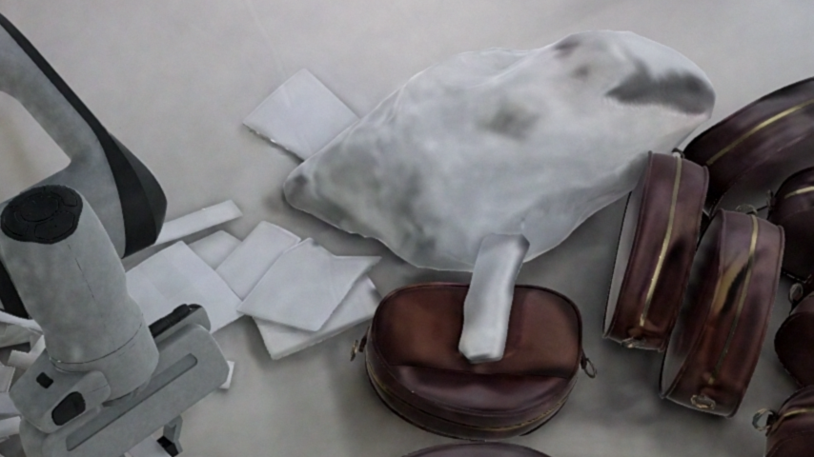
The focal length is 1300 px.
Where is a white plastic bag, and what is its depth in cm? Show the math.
Pixel: (482, 142)
Opposite edges: (378, 239), (649, 39)
Size in pixels = sqrt((649 - 378)**2 + (239 - 39)**2) = 337 px
Physical size ~ 37.8 cm
Distance from the camera = focal length * physical size / size in pixels = 1300 * 37.8 / 337 = 145.8 cm
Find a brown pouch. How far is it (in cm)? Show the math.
Pixel: (520, 377)
Opposite edges: (386, 406), (569, 299)
Size in pixels = sqrt((569 - 386)**2 + (406 - 299)**2) = 212 px
Physical size ~ 22.6 cm
Distance from the camera = focal length * physical size / size in pixels = 1300 * 22.6 / 212 = 138.6 cm
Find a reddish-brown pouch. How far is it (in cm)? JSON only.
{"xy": [702, 351], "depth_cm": 132.5}
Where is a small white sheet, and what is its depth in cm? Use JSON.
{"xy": [294, 294], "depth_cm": 145.3}
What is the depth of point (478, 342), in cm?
135.3
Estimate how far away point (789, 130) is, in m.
1.447
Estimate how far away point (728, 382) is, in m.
1.327
